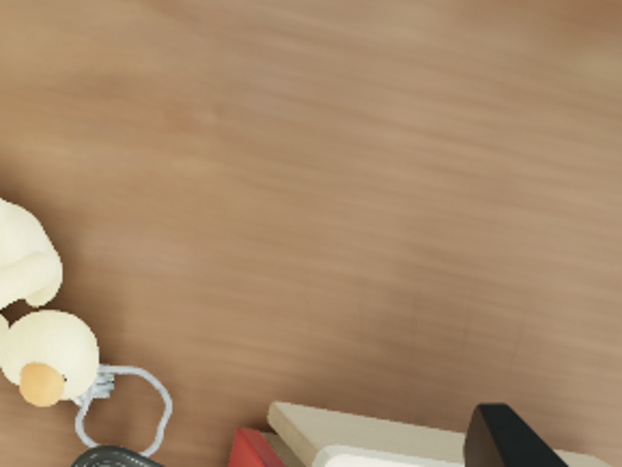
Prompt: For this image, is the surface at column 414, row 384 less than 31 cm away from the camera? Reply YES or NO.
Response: NO

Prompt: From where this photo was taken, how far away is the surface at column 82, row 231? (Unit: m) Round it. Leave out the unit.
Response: 0.36

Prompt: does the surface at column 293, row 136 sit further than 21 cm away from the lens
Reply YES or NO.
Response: YES

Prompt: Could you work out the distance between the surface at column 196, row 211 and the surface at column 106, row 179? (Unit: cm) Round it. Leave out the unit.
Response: 4

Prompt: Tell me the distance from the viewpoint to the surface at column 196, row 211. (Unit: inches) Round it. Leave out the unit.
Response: 15

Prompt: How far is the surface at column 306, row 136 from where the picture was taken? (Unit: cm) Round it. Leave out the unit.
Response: 38

